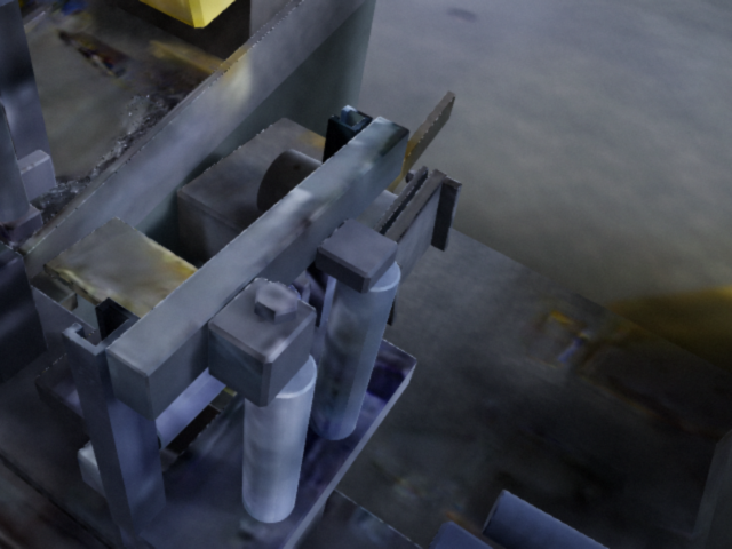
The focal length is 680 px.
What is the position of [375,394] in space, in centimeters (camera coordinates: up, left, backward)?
(-9.4, -0.8, -53.7)

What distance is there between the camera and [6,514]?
621mm

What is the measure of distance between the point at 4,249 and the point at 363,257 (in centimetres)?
41.3

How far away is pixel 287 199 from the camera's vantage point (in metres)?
0.371

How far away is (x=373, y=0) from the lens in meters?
1.238

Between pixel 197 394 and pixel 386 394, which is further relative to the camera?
pixel 386 394

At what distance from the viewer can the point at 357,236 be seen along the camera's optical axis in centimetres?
39.3

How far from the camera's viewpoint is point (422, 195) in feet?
2.841

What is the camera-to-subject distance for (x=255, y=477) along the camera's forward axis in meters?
0.408

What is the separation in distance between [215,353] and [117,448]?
0.282 ft

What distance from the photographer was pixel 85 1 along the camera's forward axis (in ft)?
3.597

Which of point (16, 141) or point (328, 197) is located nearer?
point (328, 197)

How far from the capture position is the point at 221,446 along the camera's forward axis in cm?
48.4

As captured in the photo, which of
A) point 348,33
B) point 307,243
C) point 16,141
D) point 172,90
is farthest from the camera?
point 348,33

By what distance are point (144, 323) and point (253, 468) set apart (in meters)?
0.142

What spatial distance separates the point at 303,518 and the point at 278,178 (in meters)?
0.561

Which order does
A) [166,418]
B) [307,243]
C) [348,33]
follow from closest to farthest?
[307,243] < [166,418] < [348,33]

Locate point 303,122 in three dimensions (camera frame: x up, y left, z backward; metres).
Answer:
(0.274, 0.113, -1.235)

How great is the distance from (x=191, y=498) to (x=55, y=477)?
25.5 centimetres

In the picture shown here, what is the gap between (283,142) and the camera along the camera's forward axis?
1093mm

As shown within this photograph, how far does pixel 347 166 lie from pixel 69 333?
18.1cm

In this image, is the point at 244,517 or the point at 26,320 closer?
the point at 244,517

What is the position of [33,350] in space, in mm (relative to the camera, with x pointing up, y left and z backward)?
(-79, 347, -706)
